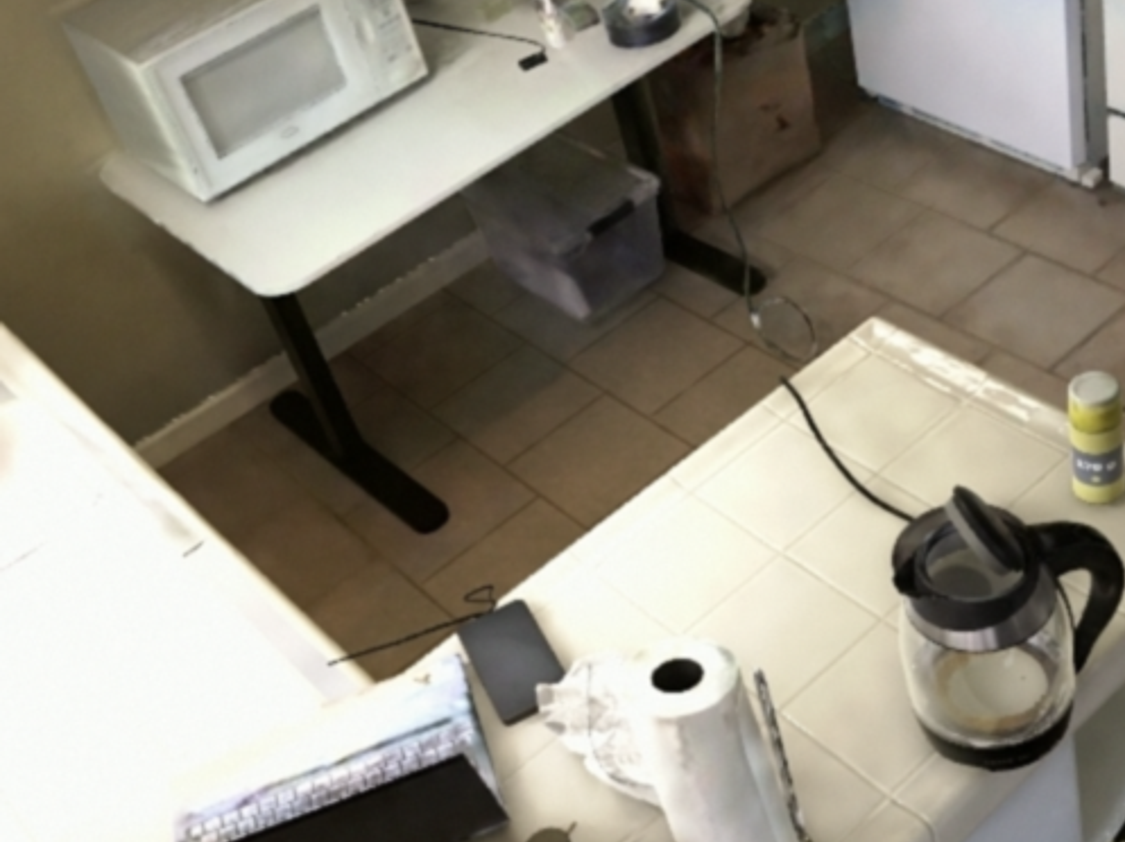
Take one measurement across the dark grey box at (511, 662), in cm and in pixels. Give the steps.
True size ~ 8.2 cm
Endpoints: (479, 679), (549, 644)
Size in the image = sqrt((549 - 479)**2 + (679 - 644)**2) = 78 px
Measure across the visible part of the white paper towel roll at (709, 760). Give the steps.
True size ~ 9.9 cm
Endpoints: (652, 780), (764, 742)
Size in the image = sqrt((764 - 652)**2 + (780 - 742)**2) = 118 px
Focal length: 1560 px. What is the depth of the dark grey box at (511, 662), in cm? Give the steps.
Distance from the camera = focal length * true size / size in the image = 1560 * 8.2 / 78 = 164.0 cm
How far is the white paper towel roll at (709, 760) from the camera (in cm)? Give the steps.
Distance from the camera = focal length * true size / size in the image = 1560 * 9.9 / 118 = 130.9 cm
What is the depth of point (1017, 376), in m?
3.26
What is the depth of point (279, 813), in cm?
156.2
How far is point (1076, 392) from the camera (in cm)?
160.4
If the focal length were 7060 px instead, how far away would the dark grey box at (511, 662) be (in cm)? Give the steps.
Distance from the camera = focal length * true size / size in the image = 7060 * 8.2 / 78 = 742.2 cm
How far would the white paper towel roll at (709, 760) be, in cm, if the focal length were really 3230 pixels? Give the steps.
Distance from the camera = focal length * true size / size in the image = 3230 * 9.9 / 118 = 271.0 cm
